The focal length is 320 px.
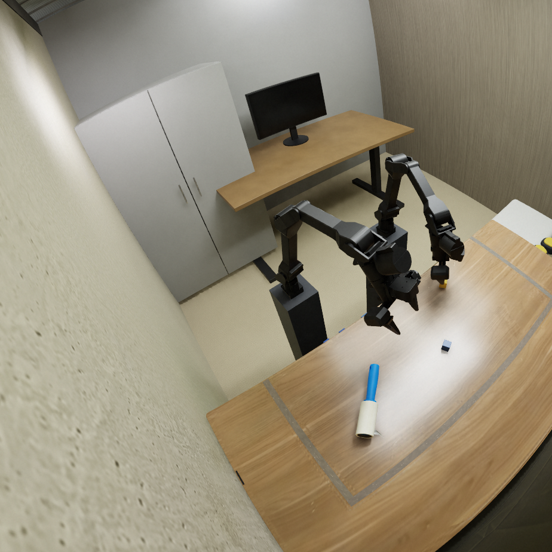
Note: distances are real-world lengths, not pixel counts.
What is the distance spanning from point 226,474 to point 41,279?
63.9 centimetres

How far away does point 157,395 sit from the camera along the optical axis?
62.9 cm

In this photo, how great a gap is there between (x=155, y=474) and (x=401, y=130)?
2.439 meters

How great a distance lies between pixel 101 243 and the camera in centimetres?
89.4

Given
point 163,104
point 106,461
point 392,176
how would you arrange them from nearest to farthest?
1. point 106,461
2. point 392,176
3. point 163,104

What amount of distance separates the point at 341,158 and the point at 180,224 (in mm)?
1127

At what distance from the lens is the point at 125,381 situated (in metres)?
0.505

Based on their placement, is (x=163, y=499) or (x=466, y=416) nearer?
(x=163, y=499)

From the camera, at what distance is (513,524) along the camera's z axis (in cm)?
36.9

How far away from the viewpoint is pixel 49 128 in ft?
2.641

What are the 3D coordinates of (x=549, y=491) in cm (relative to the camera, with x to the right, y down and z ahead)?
(54.3, 42.6, 35.0)

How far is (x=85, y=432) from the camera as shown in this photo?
0.290 m

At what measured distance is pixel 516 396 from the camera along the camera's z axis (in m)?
0.703

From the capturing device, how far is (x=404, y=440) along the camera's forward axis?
2.411 ft

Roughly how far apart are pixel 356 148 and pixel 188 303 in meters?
1.668

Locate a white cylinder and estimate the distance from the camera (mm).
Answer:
(365, 411), 781 mm

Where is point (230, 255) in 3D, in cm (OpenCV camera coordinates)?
(-33.9, -14.9, 232.9)
